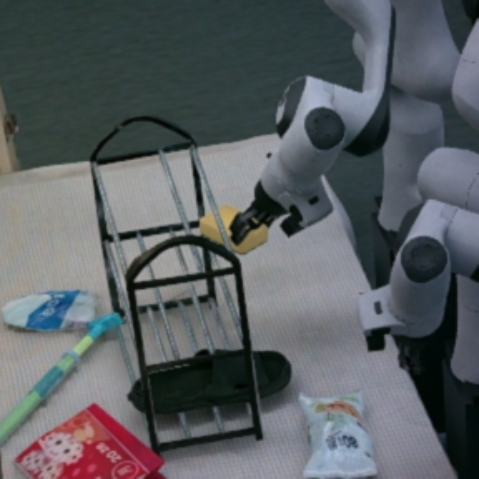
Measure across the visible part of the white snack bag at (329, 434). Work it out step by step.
Physical span ≈ 9.7 cm
Opposite edges: (307, 437), (367, 430)
Span in the image = √((367 - 307)² + (437 - 430)²) = 60 px
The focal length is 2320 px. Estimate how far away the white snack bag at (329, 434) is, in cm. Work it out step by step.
Distance from the camera = focal length · physical span / span in the image = 2320 · 9.7 / 60 = 375.1 cm
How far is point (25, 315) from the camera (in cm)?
418.6
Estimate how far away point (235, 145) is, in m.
4.667
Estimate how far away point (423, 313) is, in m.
3.484
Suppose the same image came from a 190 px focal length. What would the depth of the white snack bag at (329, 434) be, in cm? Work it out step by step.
Distance from the camera = focal length · physical span / span in the image = 190 · 9.7 / 60 = 30.7 cm
